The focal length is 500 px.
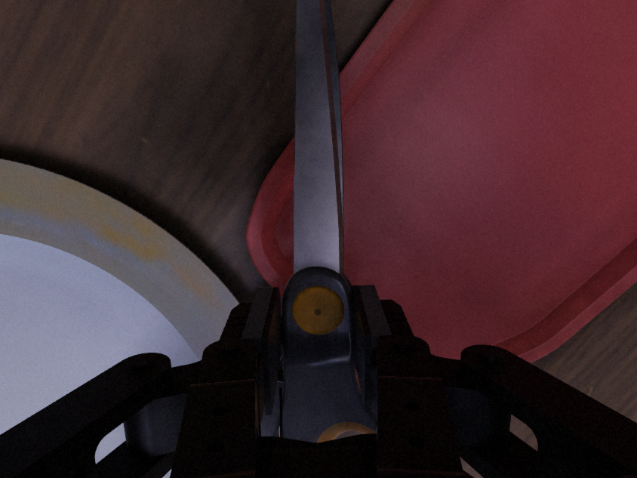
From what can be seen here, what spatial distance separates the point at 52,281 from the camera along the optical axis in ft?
0.681

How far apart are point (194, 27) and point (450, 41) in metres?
0.094

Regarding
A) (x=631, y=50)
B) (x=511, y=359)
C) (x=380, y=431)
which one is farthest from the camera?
(x=631, y=50)

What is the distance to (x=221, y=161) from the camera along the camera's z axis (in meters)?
0.197

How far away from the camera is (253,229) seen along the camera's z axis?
0.195 m

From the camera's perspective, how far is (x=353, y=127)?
0.191 m

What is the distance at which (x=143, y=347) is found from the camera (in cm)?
21.7

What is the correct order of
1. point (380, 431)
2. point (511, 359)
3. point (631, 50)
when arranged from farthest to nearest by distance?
point (631, 50) > point (511, 359) > point (380, 431)

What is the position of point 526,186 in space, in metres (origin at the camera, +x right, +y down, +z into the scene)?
(0.083, -0.021, 0.198)

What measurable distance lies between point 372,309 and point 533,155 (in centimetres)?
10.5

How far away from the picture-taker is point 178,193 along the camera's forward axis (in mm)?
200

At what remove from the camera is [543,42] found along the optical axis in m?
0.182

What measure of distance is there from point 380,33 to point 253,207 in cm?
7.8

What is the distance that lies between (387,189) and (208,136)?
0.073 meters

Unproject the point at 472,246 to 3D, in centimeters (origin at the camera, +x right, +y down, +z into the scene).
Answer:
(6.4, 0.3, 20.5)

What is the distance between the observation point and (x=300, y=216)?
0.145m

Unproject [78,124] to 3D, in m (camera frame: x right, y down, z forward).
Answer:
(-0.093, -0.044, 0.192)

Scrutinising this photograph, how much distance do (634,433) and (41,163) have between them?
208 mm

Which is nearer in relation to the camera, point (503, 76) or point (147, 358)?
point (147, 358)

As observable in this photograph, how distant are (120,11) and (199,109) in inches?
1.69

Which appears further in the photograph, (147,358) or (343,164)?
(343,164)

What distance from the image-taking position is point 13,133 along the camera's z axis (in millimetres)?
193

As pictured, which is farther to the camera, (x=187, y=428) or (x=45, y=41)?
(x=45, y=41)
